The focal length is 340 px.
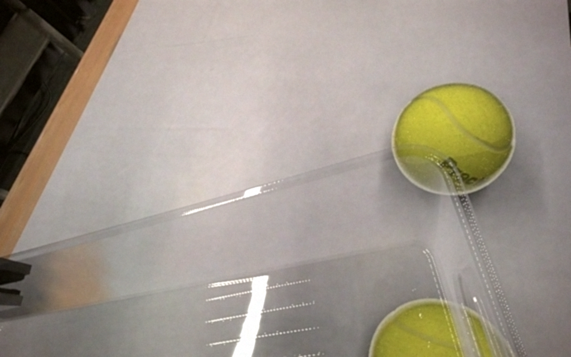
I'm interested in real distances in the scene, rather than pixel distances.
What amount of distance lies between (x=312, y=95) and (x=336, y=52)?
5.0cm

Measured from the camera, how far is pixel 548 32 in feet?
0.823

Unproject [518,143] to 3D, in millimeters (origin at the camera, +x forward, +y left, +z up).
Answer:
(227, -156, 24)

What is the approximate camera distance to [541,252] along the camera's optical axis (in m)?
0.197

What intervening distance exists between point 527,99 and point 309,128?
0.523ft

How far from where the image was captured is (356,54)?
309mm

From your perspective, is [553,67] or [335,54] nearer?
[553,67]

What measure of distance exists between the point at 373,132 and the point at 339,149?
30 mm

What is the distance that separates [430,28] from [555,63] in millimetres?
97

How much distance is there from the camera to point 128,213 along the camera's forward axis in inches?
12.90

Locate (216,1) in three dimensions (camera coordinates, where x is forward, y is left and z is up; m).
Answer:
(0.424, 0.087, 0.222)

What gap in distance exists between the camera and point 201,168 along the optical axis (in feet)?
1.045

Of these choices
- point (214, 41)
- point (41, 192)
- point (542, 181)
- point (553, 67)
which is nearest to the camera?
point (542, 181)

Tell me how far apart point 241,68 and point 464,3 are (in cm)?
21.3

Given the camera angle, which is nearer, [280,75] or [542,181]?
[542,181]

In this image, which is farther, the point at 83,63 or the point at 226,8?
the point at 83,63

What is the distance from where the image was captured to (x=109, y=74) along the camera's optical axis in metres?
0.442

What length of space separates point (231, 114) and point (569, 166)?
266 millimetres

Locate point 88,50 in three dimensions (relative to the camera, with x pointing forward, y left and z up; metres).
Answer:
(0.527, 0.306, 0.199)

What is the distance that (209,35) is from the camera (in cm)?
40.0

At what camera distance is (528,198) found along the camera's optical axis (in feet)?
0.693

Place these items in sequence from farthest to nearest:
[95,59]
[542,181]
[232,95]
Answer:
1. [95,59]
2. [232,95]
3. [542,181]

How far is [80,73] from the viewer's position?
1.662 feet
